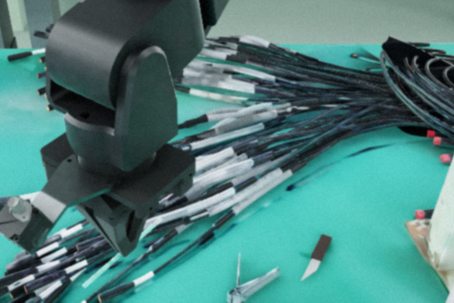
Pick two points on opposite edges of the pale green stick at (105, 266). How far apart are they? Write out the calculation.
True span ≈ 4.2 cm
Endpoints: (83, 287), (120, 254)
Span in pixels = √((120 - 83)² + (287 - 254)²) = 50 px
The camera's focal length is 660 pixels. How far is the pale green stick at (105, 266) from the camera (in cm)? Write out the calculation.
Depth = focal length × true span / span in pixels = 660 × 4.2 / 50 = 55.4 cm
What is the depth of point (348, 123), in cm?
75.2
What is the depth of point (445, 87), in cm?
74.9
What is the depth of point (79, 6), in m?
0.436
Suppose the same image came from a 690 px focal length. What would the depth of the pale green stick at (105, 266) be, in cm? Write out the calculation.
Depth = focal length × true span / span in pixels = 690 × 4.2 / 50 = 58.0 cm
